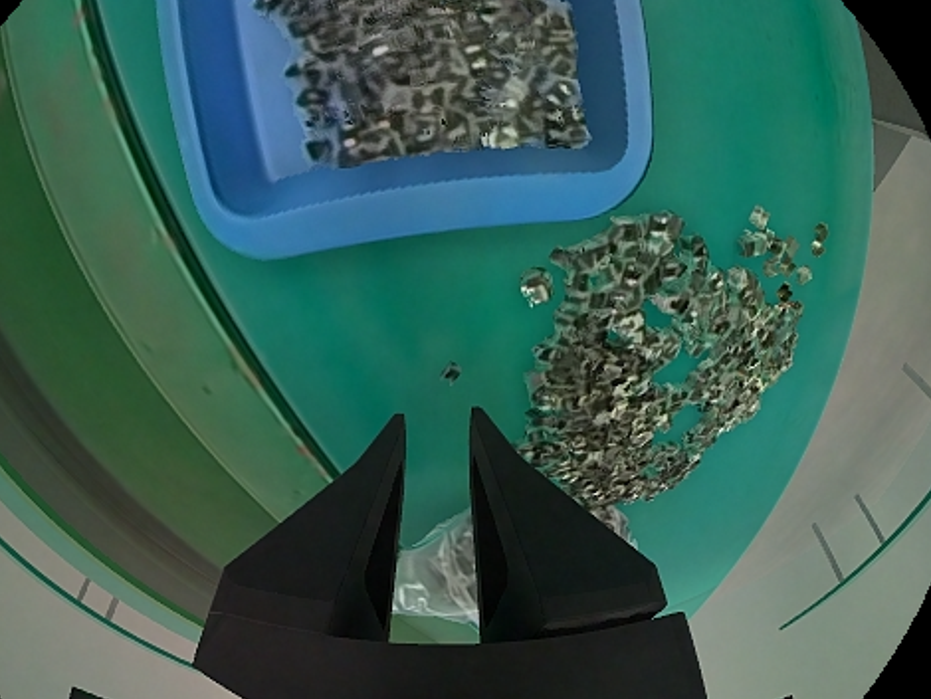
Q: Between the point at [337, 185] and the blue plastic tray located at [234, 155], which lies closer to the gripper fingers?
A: point at [337, 185]
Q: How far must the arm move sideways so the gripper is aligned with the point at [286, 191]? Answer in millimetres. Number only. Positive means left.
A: 41
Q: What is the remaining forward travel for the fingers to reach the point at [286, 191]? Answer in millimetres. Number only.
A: 11
